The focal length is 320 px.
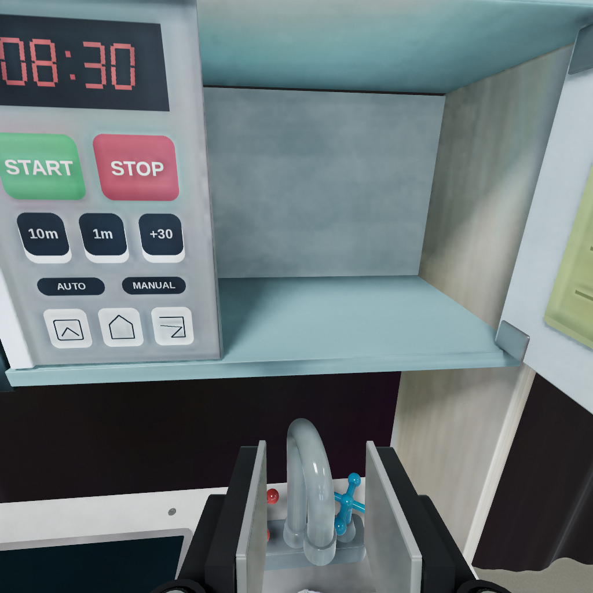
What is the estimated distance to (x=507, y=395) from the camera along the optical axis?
17.0 cm

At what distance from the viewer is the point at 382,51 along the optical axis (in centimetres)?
14.6

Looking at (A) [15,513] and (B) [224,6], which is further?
(A) [15,513]

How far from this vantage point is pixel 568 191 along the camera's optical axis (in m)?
0.120

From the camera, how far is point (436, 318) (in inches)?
7.39

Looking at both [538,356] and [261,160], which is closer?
[538,356]

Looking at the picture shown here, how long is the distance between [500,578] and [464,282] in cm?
125.6

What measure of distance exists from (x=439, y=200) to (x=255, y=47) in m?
0.154

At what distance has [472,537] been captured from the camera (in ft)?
0.677

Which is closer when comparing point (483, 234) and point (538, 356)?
point (538, 356)

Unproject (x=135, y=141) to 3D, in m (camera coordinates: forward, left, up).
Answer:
(0.110, 0.055, 0.053)

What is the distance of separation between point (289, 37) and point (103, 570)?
41.4cm

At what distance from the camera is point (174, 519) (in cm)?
32.9

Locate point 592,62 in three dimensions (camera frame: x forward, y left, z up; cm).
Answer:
(11.0, -10.1, 8.0)

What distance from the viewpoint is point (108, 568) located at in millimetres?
284

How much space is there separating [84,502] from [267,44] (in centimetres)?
44.3

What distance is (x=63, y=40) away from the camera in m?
0.099
